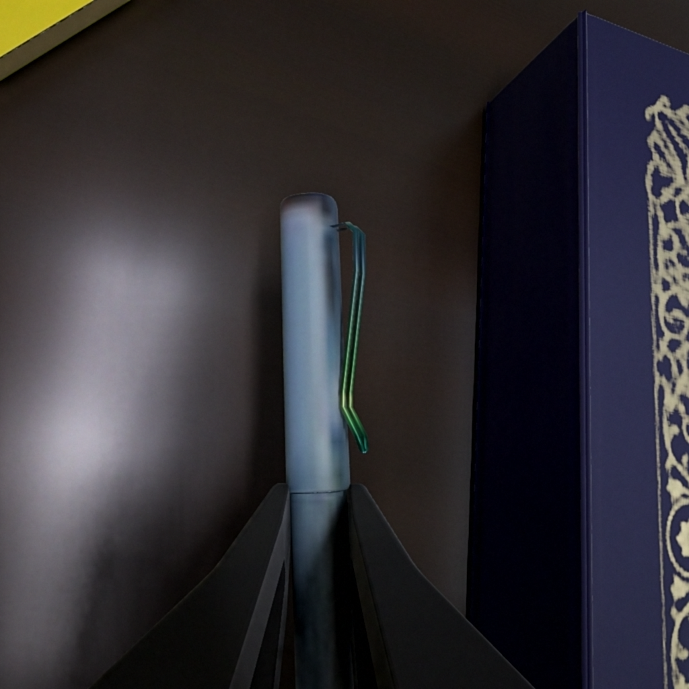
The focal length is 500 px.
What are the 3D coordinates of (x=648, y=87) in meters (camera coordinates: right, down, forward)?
(0.101, -0.085, 0.166)

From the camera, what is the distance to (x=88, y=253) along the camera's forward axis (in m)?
0.14

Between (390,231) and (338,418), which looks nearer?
(338,418)

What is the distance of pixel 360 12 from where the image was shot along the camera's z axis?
194 mm

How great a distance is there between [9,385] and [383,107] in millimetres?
156

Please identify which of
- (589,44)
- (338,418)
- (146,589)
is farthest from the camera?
(589,44)

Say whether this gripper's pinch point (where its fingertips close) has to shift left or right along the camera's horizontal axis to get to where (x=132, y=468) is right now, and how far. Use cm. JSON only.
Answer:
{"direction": "left", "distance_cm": 5.4}

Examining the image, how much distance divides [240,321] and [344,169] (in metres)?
0.07

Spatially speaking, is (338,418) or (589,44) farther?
(589,44)

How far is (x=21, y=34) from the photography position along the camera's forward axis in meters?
0.14

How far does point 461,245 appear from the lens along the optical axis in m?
0.20

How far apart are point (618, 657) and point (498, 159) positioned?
0.17 metres

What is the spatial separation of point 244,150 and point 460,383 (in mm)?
112

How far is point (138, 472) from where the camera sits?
14.2cm

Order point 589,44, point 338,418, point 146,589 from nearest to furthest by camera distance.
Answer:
point 338,418 → point 146,589 → point 589,44

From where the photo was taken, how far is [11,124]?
143mm

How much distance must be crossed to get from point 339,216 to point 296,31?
0.228 ft

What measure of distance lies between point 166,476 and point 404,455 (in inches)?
3.05

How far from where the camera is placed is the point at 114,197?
0.493 ft

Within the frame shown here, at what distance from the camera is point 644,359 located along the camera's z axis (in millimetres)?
147

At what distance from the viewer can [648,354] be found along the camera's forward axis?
0.15 meters

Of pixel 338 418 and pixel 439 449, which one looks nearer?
pixel 338 418

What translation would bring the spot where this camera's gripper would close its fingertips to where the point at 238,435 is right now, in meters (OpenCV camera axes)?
(-0.027, -0.007, 0.045)

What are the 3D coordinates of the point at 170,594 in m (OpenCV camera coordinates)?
(-0.049, 0.070, 0.141)

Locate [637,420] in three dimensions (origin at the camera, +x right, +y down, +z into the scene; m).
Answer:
(0.083, 0.022, 0.143)

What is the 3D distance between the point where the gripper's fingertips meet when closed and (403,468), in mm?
70

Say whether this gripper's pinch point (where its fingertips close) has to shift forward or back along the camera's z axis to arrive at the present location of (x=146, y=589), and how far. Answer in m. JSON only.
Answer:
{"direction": "forward", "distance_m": 0.030}
